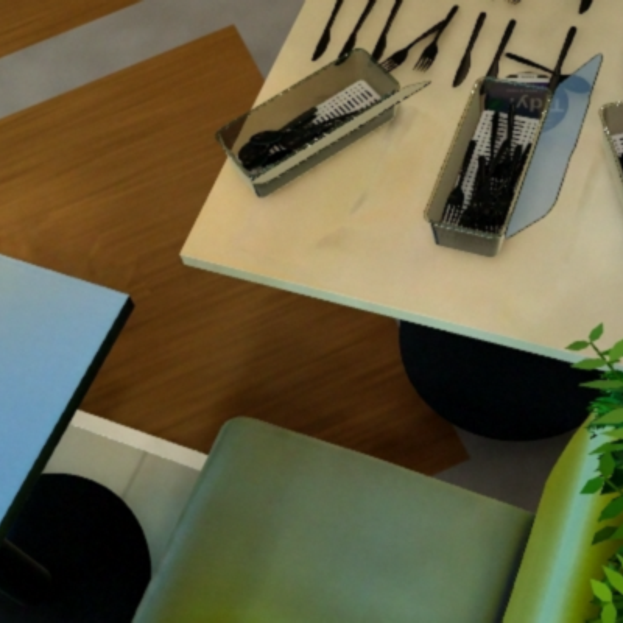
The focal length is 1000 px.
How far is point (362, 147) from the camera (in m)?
1.460
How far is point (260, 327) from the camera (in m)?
2.195
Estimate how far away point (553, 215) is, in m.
1.353
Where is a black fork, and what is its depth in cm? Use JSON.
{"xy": [500, 201], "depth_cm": 134.8}
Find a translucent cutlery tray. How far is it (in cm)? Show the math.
Position in the image: (355, 64)
Edges: (233, 168), (390, 74)
Span in the image = √((390 - 233)² + (168 - 74)²) = 183 px
True span ≈ 27.1 cm
Depth = focal length × true span / span in the image = 1000 × 27.1 / 183 = 148.1 cm
